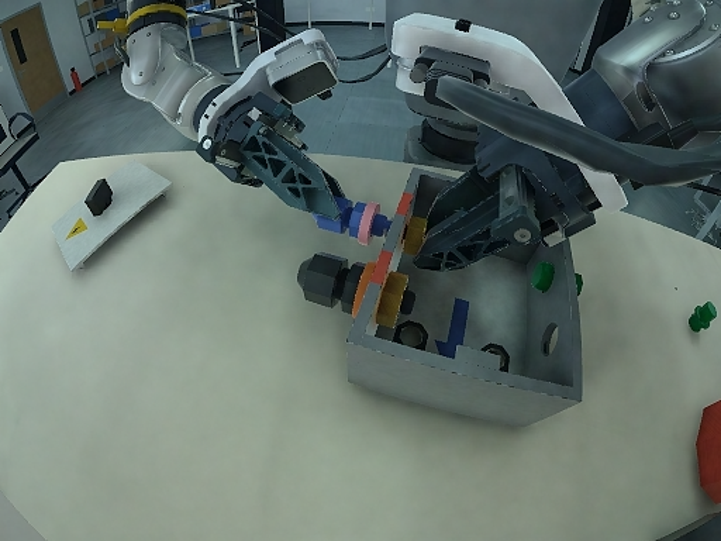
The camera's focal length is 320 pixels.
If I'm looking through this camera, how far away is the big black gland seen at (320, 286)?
157 mm or so.
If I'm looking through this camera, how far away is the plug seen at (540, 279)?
169 mm or so.
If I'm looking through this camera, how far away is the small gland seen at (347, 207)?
192 mm or so.
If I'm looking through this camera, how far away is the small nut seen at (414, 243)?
180 mm or so.
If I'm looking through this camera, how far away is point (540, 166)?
101 mm or so.
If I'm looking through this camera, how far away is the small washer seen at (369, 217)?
183 mm or so.
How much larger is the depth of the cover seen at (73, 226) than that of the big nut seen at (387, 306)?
The cover seen at (73, 226) is 73 mm farther back.
